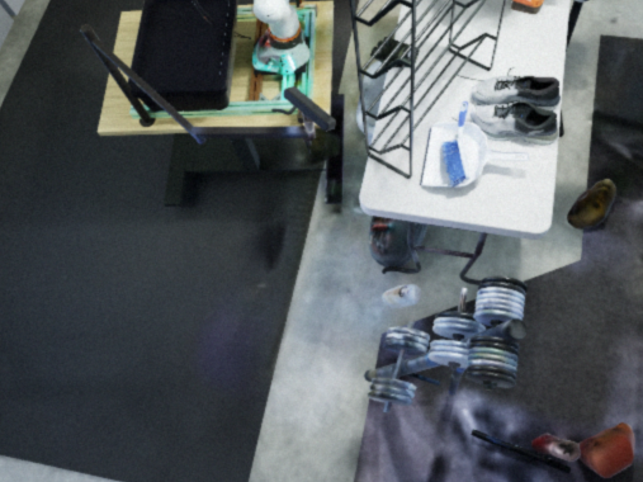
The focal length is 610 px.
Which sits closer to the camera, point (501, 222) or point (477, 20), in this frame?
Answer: It's point (501, 222).
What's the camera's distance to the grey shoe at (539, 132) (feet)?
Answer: 6.4 ft from the camera.
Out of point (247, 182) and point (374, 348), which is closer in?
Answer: That's point (374, 348).
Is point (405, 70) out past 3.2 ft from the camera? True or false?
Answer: true
